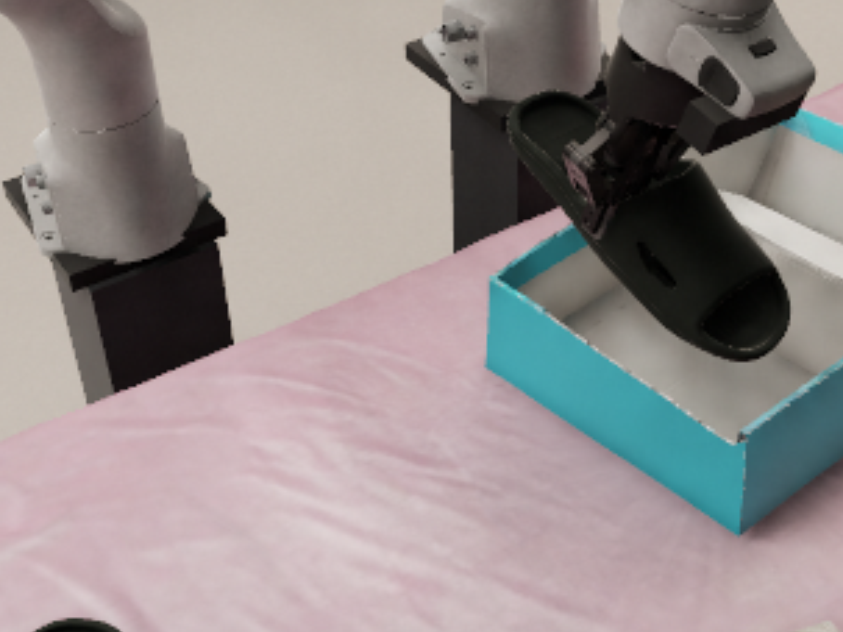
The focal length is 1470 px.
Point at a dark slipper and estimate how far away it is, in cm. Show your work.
Pixel: (744, 313)
Edge pixels: (601, 261), (709, 176)
Apparent span = √((709 - 601)² + (261 - 176)²) = 137 px
Actual span ≈ 9.8 cm
Depth = focal length × actual span / apparent span = 1470 × 9.8 / 137 = 105.2 cm
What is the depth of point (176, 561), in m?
1.16
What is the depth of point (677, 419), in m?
1.12
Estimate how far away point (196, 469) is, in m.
1.24
